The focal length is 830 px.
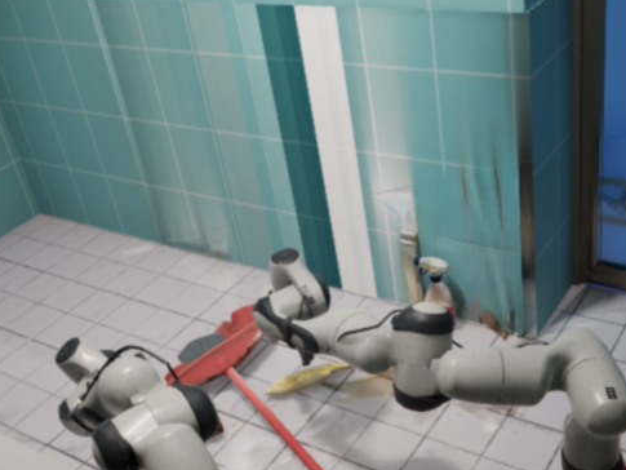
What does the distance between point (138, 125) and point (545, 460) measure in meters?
1.686

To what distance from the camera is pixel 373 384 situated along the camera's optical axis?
7.258 feet

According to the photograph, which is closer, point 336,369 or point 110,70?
point 336,369

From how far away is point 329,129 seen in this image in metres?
2.320

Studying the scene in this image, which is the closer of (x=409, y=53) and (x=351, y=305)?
(x=409, y=53)

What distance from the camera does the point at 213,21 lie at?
2.368 meters

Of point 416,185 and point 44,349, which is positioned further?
point 44,349

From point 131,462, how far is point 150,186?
5.525ft

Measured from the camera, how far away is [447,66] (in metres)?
2.004

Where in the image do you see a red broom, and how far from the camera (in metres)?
(221, 345), 2.330 metres

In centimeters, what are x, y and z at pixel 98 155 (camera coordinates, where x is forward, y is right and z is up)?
(301.9, -76.9, 28.5)

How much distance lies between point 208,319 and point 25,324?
63.6 centimetres

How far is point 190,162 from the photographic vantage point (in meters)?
2.737

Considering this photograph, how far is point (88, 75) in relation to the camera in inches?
110.94

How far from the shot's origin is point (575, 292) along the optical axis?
2411 millimetres

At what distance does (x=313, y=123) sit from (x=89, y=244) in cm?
122.2

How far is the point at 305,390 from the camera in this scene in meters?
2.236

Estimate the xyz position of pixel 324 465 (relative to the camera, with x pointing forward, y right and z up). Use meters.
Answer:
(1.989, 0.028, -0.555)
